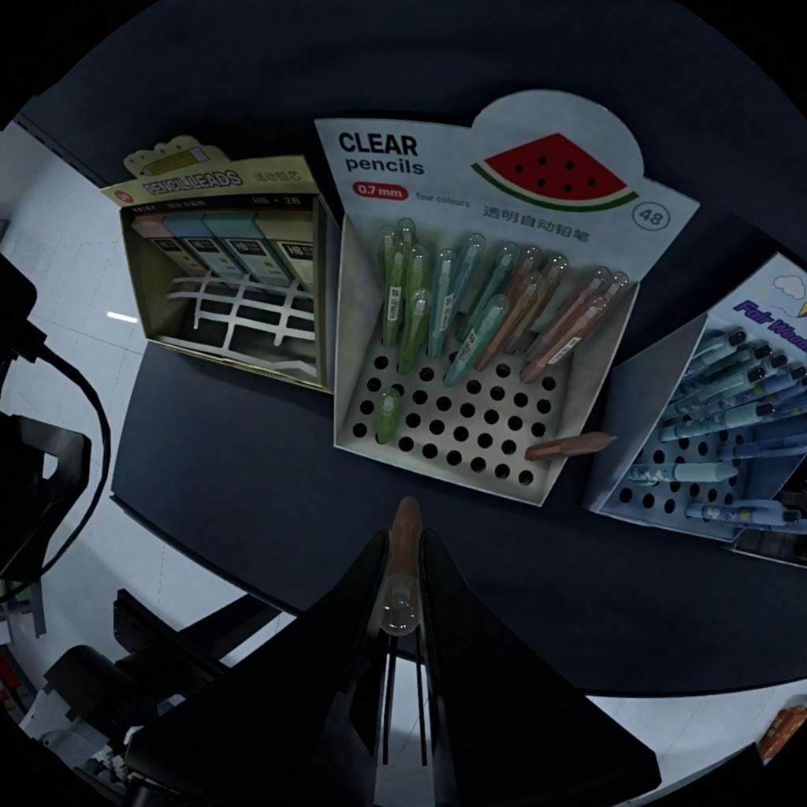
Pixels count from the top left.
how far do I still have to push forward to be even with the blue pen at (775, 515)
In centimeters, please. 2.1
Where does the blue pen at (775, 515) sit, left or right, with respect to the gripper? right
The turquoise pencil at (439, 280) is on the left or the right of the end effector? right
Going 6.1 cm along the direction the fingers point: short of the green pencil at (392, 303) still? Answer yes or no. Yes
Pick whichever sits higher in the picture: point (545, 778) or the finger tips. The finger tips
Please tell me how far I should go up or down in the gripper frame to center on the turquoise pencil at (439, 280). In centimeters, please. up: 6.3
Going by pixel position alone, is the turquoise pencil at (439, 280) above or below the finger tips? Above
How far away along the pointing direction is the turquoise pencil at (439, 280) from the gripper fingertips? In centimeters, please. 11.0
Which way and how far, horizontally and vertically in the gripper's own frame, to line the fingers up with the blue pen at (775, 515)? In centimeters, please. right: 22.0, down: 3.5
